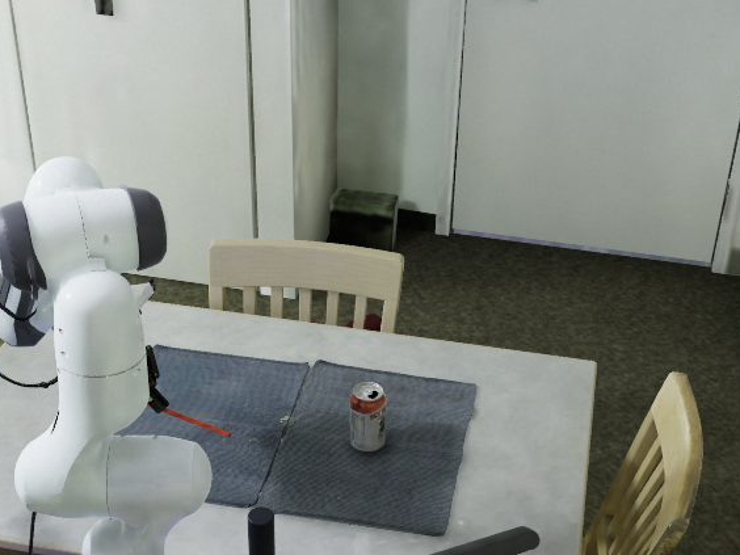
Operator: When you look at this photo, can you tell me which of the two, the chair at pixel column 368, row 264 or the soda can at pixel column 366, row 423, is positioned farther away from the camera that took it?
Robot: the chair
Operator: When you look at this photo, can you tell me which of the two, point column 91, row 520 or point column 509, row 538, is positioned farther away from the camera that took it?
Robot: point column 91, row 520
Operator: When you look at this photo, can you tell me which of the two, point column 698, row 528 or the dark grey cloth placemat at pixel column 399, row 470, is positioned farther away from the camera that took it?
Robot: point column 698, row 528
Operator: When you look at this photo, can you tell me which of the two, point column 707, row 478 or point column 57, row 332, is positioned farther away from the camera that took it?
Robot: point column 707, row 478
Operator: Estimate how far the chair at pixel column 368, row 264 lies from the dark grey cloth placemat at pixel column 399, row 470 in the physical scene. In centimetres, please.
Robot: 56 cm
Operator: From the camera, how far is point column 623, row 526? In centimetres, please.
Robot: 231 cm
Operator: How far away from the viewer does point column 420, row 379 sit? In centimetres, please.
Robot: 246 cm
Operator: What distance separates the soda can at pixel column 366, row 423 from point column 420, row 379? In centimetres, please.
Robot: 27 cm
